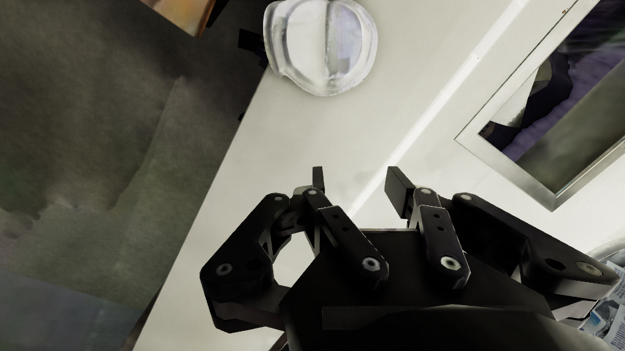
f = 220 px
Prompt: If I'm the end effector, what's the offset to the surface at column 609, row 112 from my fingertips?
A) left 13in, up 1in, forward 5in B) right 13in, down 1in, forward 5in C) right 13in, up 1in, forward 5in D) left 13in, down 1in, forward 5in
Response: C) right 13in, up 1in, forward 5in

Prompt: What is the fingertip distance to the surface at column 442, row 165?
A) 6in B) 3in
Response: A) 6in

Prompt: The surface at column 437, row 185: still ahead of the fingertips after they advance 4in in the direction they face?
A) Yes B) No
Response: B) No

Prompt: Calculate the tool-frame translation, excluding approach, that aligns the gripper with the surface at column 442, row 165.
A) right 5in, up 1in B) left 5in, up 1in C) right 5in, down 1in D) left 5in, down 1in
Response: C) right 5in, down 1in

